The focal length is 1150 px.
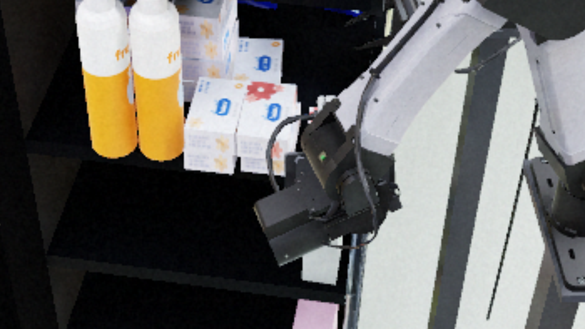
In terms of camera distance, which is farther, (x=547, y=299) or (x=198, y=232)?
(x=198, y=232)

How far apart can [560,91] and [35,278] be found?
0.827 m

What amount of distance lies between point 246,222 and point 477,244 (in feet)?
4.245

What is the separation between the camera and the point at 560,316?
56.31 inches

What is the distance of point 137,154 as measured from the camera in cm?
141.6

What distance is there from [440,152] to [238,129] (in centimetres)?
175.3

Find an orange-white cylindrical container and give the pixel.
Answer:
(114, 96)

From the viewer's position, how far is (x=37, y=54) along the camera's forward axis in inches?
56.54

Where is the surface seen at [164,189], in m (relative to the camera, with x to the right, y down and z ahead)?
(-0.187, 0.037, 1.675)

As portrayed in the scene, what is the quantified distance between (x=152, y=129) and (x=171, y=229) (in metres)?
0.285

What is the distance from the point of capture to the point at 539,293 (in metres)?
1.436

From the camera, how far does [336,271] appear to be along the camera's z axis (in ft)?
5.079

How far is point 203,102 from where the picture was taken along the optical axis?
4.521ft

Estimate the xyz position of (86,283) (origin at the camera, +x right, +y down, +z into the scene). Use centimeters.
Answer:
(-32.4, 18.7, 180.0)

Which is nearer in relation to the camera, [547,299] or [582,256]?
[582,256]

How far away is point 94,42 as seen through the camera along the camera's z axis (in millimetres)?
1278

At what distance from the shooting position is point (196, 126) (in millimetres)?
1349

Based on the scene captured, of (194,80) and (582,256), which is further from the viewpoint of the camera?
(194,80)
